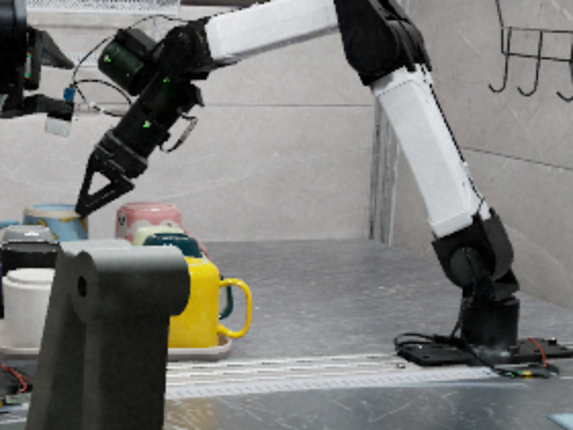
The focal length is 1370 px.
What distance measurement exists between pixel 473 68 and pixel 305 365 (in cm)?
83.6

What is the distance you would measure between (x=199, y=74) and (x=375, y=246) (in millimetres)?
651

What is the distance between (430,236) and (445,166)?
0.748 meters

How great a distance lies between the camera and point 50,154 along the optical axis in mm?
2163

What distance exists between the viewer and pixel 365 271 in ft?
6.828

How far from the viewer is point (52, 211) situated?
1720mm

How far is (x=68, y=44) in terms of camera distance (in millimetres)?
2148

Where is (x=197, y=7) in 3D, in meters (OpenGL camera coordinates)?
(-0.145, 0.338, -2.231)

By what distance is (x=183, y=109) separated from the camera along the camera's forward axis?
1.734 meters

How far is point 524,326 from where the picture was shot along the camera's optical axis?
1773 millimetres

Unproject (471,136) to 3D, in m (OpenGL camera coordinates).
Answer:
(0.291, 0.125, -2.211)

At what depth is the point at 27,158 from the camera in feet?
7.046

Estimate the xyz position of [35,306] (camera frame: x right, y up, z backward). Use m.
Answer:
(-0.269, -0.098, -1.460)

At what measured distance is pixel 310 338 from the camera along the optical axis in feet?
5.384

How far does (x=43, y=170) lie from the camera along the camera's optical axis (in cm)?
216.2
